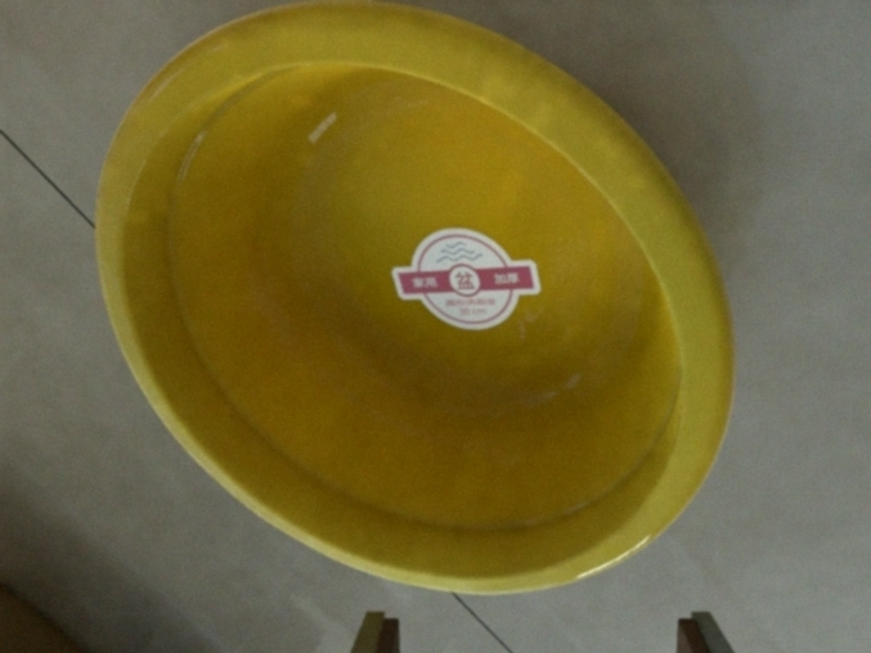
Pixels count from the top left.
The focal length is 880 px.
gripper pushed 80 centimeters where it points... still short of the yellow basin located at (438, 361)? No
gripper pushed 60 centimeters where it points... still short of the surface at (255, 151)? No
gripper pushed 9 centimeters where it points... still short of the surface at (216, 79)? Yes
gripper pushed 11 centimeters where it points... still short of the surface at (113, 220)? Yes
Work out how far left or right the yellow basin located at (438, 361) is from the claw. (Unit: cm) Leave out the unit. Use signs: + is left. 4.3
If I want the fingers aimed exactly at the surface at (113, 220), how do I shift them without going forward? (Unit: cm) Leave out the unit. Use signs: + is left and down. [17.9, -7.6]
